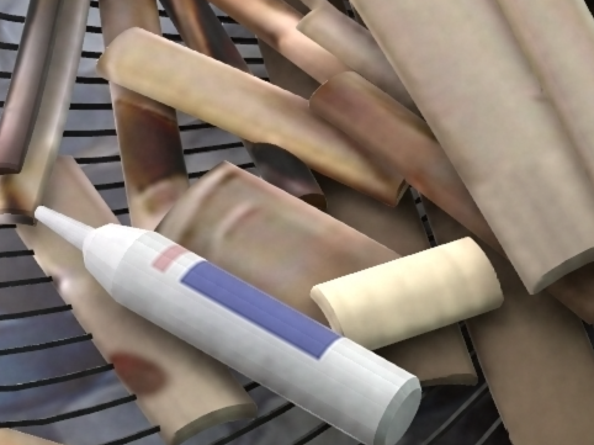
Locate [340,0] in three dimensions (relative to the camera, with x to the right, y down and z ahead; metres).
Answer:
(0.012, -0.059, 0.561)

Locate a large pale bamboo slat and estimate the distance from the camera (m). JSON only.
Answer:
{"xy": [531, 200], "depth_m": 0.477}

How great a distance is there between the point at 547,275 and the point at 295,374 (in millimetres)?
61

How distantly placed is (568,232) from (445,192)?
3.6 centimetres

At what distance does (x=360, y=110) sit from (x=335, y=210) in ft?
0.08

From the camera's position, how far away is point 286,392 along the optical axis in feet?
1.49

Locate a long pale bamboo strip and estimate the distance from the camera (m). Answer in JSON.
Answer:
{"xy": [563, 27], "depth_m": 0.506}

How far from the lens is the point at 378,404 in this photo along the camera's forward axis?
444 mm

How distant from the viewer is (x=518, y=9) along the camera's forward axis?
51.2 cm

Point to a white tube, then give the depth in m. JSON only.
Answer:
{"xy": [203, 290], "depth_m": 0.461}

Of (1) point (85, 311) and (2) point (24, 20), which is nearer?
(1) point (85, 311)

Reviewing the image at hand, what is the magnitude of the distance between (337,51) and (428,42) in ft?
0.10

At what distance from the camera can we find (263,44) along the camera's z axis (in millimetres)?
551

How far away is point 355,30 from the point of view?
53.4 centimetres

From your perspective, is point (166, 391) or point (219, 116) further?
point (219, 116)

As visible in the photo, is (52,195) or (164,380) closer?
(164,380)

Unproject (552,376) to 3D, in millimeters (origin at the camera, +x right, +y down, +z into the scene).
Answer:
(56, 34, 465)

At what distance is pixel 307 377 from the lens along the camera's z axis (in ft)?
1.48

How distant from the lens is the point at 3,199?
0.50 m

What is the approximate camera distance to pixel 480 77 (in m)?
0.50
